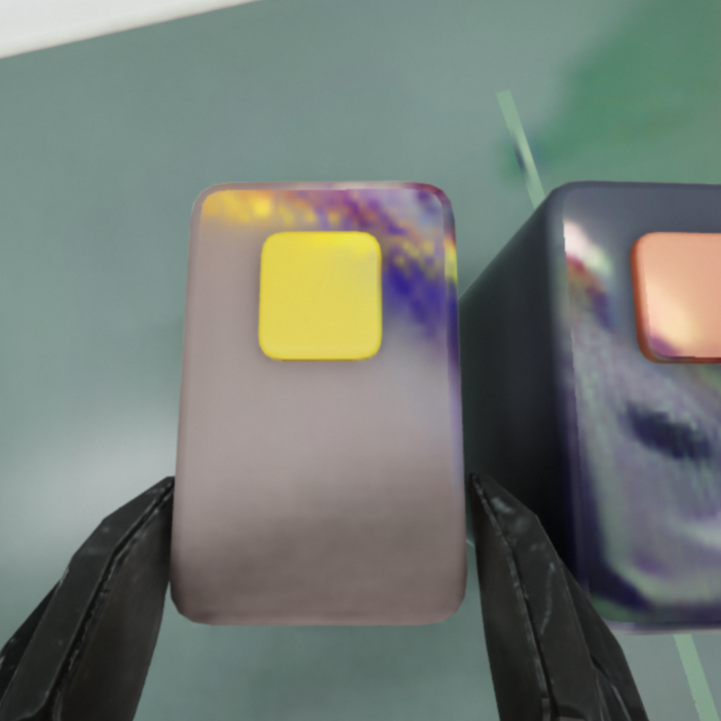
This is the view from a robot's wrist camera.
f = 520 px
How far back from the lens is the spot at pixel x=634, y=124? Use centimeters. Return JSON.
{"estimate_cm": 21.0}

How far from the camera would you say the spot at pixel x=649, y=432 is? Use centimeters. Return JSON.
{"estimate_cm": 9.8}

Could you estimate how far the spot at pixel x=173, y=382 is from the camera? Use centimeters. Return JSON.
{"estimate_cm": 19.5}

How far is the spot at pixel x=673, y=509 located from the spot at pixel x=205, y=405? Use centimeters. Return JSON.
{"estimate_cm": 8.9}

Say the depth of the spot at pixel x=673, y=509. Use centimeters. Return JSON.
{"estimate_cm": 9.6}

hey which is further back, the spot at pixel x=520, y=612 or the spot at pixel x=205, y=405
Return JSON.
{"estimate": "spot at pixel x=205, y=405"}

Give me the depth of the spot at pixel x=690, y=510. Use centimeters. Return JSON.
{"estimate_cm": 9.6}

